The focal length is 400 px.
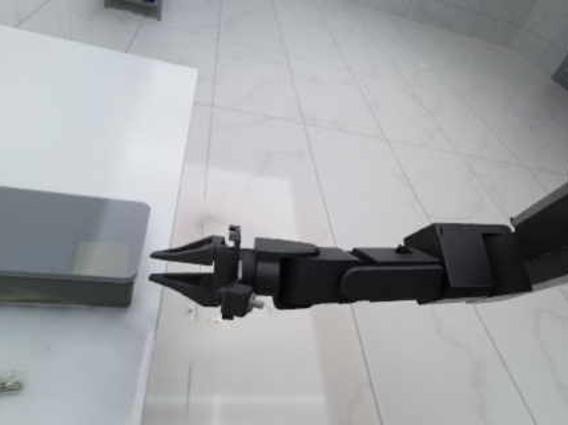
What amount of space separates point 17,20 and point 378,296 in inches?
83.75

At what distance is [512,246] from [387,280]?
0.206 metres

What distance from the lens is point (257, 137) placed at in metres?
2.345

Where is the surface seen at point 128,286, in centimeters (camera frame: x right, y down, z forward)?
(-19.5, 9.2, 50.5)

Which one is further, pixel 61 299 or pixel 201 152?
pixel 201 152

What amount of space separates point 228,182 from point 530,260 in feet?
5.369

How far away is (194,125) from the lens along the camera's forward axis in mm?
2268

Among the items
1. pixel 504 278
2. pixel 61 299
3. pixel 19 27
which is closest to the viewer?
pixel 61 299

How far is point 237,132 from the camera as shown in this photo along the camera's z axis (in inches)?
91.83

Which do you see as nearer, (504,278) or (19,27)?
(504,278)

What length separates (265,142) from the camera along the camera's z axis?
2324 millimetres

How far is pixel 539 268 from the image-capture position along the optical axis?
42.7 centimetres

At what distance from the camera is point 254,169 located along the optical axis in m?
2.099

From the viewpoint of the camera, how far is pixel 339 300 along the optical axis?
1.614 ft

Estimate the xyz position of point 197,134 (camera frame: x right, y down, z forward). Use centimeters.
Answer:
(-47.5, -42.8, 220.4)

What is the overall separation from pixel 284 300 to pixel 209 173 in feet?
5.140

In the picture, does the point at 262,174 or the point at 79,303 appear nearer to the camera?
the point at 79,303

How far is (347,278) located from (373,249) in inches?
3.68

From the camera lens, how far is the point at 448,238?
0.542 meters

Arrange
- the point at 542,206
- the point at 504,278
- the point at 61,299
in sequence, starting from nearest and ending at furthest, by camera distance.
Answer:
the point at 542,206 → the point at 61,299 → the point at 504,278

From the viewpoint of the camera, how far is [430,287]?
1.702 ft

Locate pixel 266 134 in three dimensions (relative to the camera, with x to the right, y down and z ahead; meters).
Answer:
(-0.104, -0.467, 2.396)

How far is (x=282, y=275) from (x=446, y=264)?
22.1 centimetres
